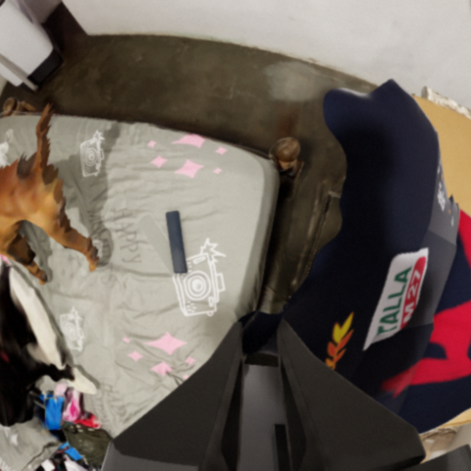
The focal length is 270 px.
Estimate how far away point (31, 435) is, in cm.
53.3
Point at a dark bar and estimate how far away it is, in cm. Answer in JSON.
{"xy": [173, 229], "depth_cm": 68.6}
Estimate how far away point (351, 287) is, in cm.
14.3
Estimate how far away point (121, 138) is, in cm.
71.6
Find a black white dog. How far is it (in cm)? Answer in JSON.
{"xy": [5, 362], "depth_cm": 57.6}
